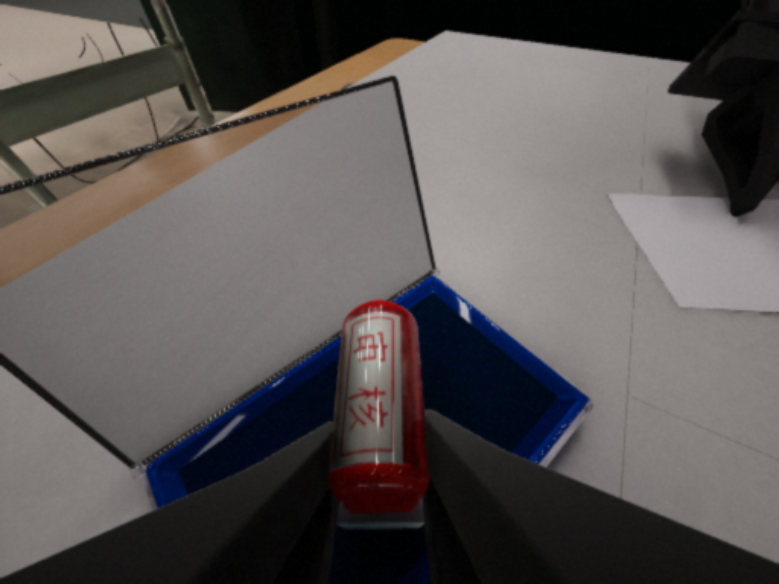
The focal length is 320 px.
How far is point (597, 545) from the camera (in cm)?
2.1
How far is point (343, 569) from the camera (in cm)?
8.9
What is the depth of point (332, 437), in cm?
6.4
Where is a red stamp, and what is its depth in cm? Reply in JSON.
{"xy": [394, 437], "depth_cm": 5.7}
